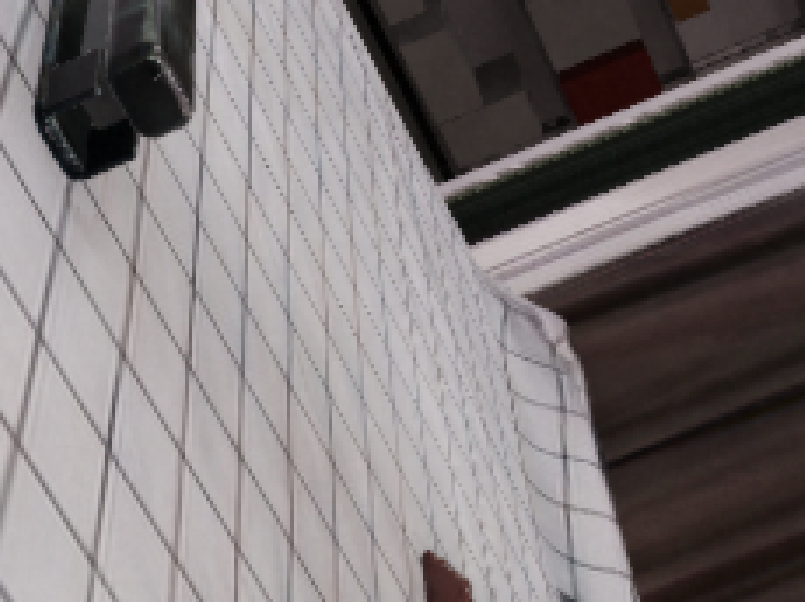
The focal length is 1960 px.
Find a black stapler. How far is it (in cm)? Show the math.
Position in the image: (117, 43)
Edges: (42, 48), (195, 48)
Apparent size = 195 − 42 = 153 px
Physical size ≈ 4.6 cm
Distance from the camera = focal length × physical size / apparent size = 1960 × 4.6 / 153 = 58.9 cm
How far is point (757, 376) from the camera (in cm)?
129.1
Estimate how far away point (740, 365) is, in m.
1.304
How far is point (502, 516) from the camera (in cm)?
106.1
